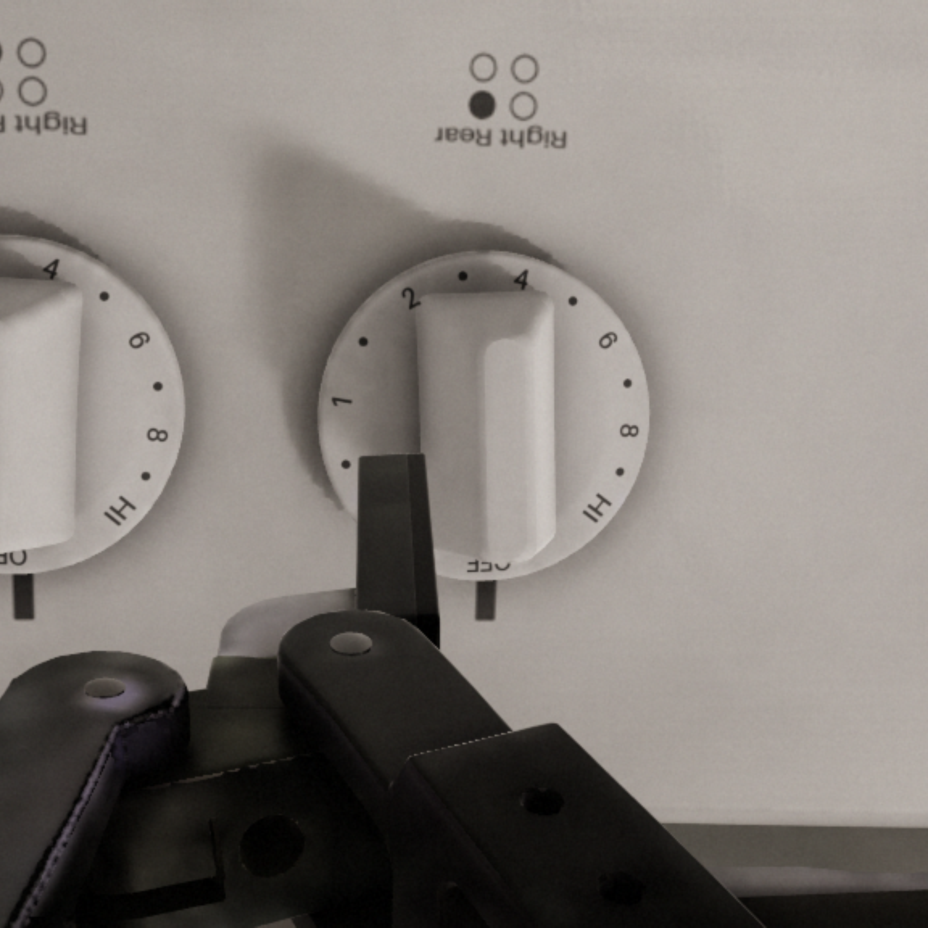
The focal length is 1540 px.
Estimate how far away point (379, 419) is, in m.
0.237
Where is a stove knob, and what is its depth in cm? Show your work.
Position in the image: (563, 382)
Edge pixels: (346, 323), (623, 500)
Size in pixels = √((623 - 346)² + (500 - 323)²) = 329 px
Real size ≈ 5.2 cm
Distance = focal length × real size / size in pixels = 1540 × 5.2 / 329 = 24.3 cm
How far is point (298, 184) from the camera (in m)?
0.237
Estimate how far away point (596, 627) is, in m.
0.255
